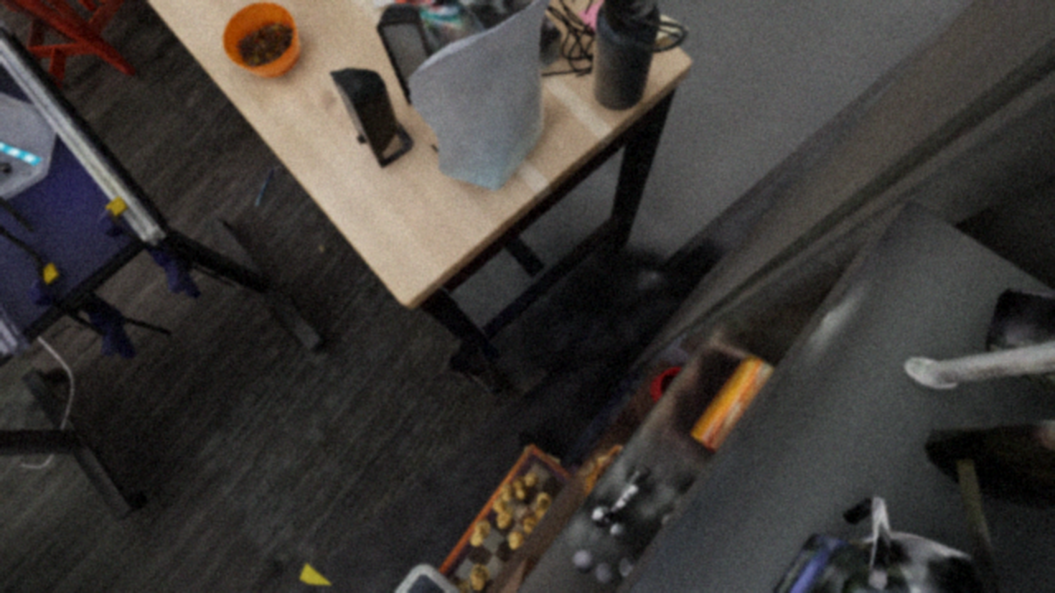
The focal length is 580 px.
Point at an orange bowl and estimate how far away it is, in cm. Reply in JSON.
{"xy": [244, 27], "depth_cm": 95.3}
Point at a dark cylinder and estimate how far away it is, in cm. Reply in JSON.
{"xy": [633, 51], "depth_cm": 75.5}
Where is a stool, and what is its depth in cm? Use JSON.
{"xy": [73, 46], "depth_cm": 196.3}
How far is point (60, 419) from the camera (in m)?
1.76
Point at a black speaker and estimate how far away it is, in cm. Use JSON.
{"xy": [366, 116], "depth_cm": 78.4}
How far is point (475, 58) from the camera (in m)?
0.65
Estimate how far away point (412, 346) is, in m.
1.84
